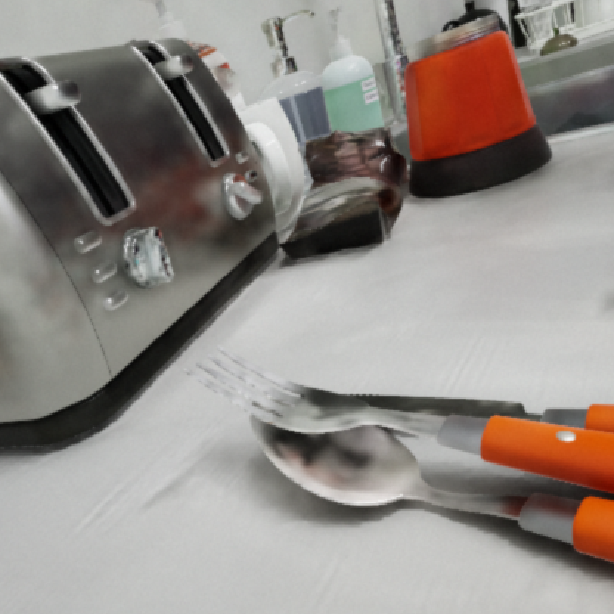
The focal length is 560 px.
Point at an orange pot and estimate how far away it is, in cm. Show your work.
Pixel: (480, 89)
Endpoints: (438, 53), (486, 188)
Span in pixels = √((486 − 438)² + (188 − 53)²) = 143 px
Actual span ≈ 10.8 cm
Depth = focal length × actual span / span in pixels = 560 × 10.8 / 143 = 42.3 cm
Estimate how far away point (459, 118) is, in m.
0.428
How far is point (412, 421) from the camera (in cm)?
17.0
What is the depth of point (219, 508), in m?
0.194
